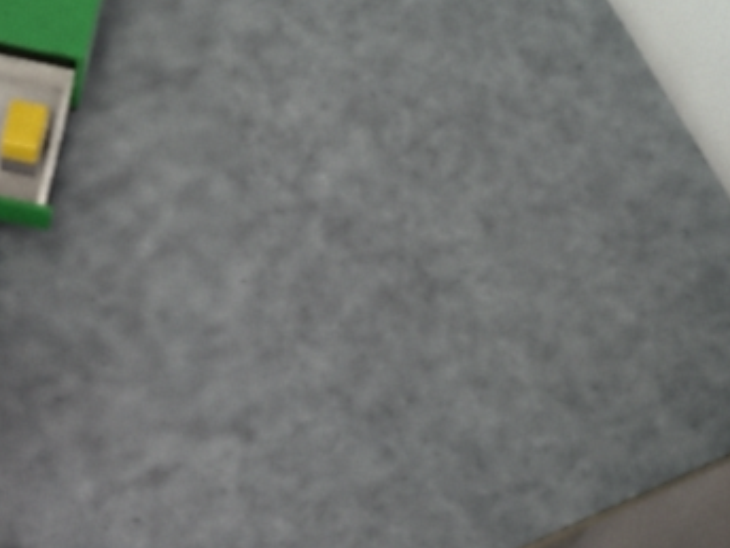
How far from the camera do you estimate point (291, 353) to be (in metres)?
0.962

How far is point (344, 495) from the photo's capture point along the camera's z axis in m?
0.940

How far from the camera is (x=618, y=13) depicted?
109.0 cm

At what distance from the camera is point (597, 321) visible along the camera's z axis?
99.5 cm

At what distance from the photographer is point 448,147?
1.018 m

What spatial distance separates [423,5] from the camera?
1049mm

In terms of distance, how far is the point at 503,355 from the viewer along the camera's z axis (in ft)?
3.215
